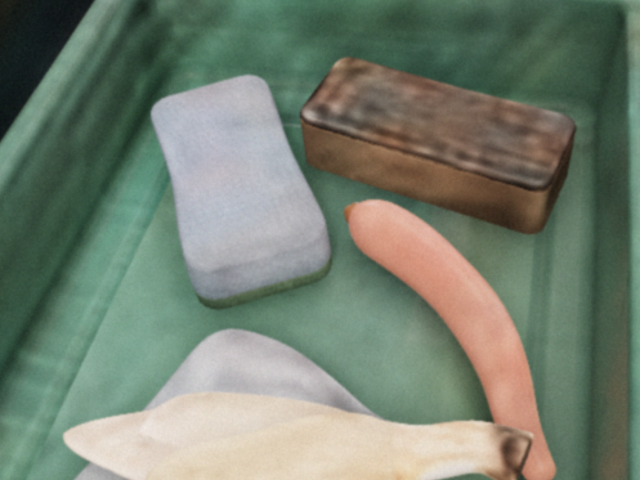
Q1. how much deeper in the frame is the dark brown block at (404, 126) than the curved pinkish food at (509, 403)
(in cm) Just the number.
A1. 7.2

Q2. Depth-wise, which is further back, the banana peel at (222, 452) or the sponge at (268, 245)?
A2. sponge

Q3. Give an estimate of the distance between the dark brown block at (404, 126) and the banana peel at (222, 452). (in cm) Just the number.
A3. 17.5

Q4. In this picture, how far from the camera is the spot at (544, 452) (cm)? Just the number.
A4. 30.2

Q5. Quick one: depth of the spot at (487, 386) (cm)? Just the number.
A5. 32.3

Q6. Is the spot at (506, 28) less than 80 centimetres out from the lens? Answer yes or no.
A6. Yes

Q7. Please determine how far apart the curved pinkish food at (509, 403) and the sponge at (268, 245) are. (in cm) Just the number.
A7. 11.6

